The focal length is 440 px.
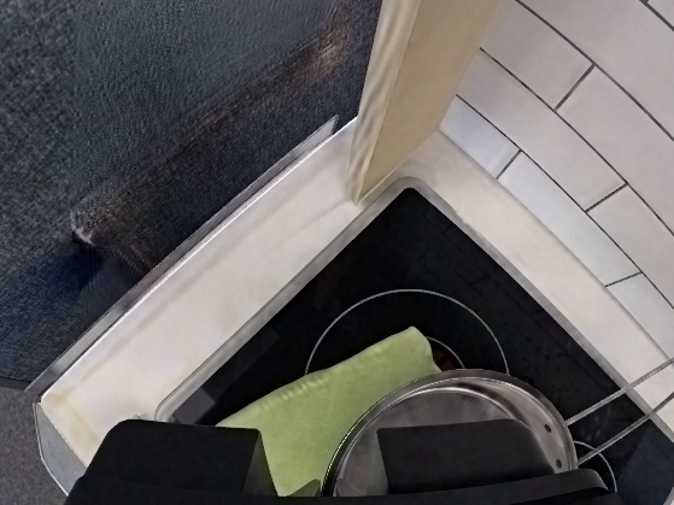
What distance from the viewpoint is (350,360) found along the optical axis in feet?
0.644

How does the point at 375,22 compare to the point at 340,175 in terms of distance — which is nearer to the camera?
the point at 340,175

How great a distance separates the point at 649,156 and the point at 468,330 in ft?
0.399

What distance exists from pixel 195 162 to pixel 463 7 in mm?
336

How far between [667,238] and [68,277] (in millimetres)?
457

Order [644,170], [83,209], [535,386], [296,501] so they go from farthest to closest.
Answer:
1. [83,209]
2. [535,386]
3. [644,170]
4. [296,501]

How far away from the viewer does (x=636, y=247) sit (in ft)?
0.640

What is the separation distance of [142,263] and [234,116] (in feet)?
0.633

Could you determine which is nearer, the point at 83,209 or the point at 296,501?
the point at 296,501

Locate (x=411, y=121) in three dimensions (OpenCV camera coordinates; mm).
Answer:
(33, -58, 189)

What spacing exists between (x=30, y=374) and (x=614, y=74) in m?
0.569

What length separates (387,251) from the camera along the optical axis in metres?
0.224

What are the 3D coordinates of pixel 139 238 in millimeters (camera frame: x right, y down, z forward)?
(-202, -13, 422)

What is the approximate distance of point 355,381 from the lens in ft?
0.635

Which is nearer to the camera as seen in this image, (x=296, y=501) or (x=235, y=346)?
(x=296, y=501)

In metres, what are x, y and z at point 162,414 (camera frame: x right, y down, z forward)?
(-0.083, 0.077, 0.190)

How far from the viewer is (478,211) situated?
0.240 m

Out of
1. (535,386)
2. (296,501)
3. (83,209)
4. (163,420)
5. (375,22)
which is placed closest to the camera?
(296,501)

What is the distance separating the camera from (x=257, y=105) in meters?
0.423

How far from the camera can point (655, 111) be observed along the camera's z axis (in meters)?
0.137

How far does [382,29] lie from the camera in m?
0.126

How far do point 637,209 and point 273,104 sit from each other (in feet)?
1.196

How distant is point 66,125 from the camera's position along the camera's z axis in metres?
0.255
